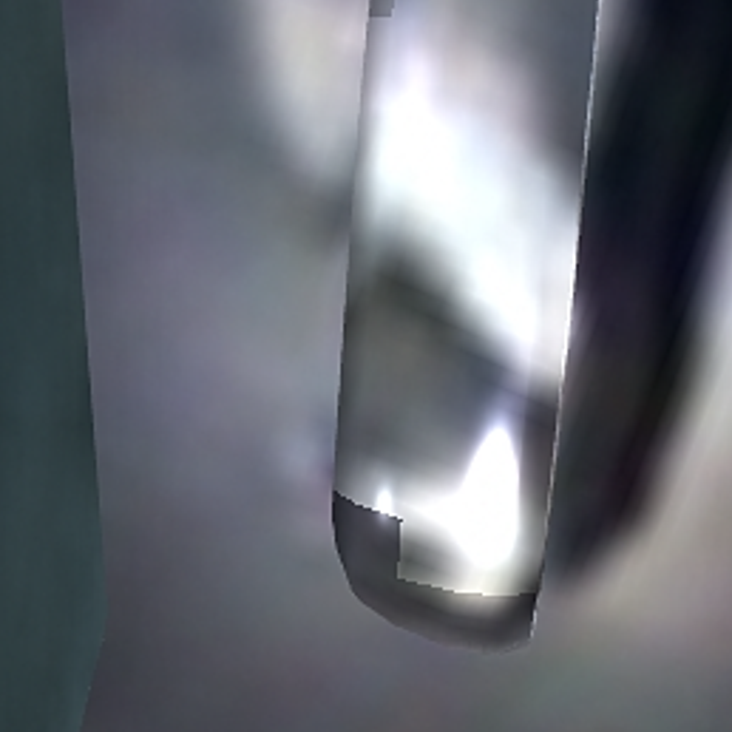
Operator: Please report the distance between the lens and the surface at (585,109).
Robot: 10.5 cm
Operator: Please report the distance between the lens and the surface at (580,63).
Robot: 10.5 cm
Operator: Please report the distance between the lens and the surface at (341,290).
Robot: 11.0 cm
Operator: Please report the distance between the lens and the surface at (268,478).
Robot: 11.4 cm
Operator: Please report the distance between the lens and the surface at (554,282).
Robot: 10.7 cm
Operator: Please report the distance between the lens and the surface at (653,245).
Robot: 11.0 cm
